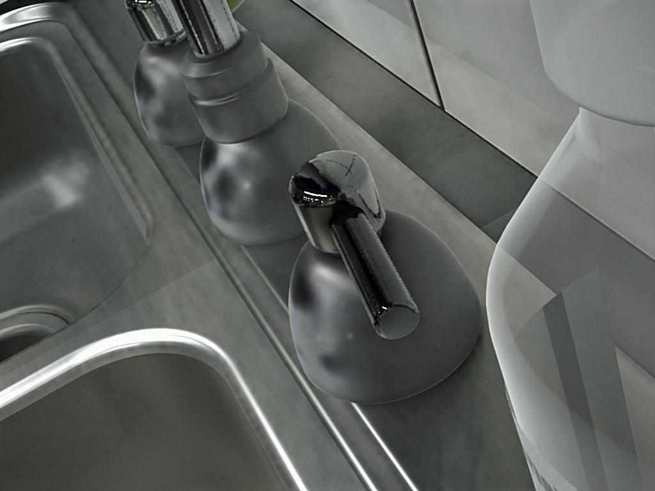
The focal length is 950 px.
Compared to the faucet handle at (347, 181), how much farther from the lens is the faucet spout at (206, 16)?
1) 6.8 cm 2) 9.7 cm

1

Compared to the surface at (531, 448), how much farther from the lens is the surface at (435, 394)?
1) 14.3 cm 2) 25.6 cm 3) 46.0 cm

1

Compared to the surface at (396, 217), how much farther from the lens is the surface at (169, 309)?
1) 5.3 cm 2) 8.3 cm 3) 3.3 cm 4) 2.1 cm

2

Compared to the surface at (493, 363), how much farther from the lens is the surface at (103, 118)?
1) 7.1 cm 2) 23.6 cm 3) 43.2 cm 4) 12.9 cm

2

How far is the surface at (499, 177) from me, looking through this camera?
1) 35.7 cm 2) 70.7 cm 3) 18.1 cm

1

